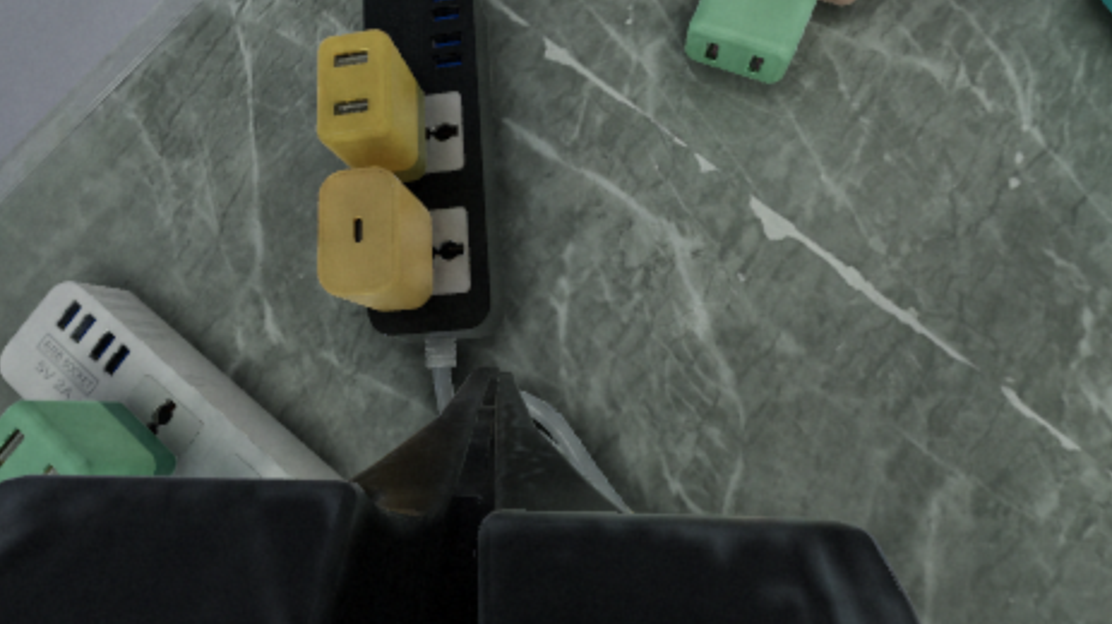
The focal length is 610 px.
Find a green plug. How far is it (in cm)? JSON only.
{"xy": [757, 30], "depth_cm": 23.4}
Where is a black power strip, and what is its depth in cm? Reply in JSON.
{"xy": [467, 255], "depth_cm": 23.6}
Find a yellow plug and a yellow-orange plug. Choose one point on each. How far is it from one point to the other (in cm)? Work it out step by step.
Yellow plug: pixel (392, 128), depth ≈ 20.6 cm
Yellow-orange plug: pixel (361, 243), depth ≈ 19.8 cm
Gap across the image ≈ 4.0 cm
Depth gap = 20.6 - 19.8 = 0.8 cm
Total distance = √(gap across the image² + depth gap²) = √(4.0² + 0.8²) = 4.1 cm
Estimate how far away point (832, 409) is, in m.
0.23
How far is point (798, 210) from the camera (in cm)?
25.2
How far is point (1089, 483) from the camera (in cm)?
21.8
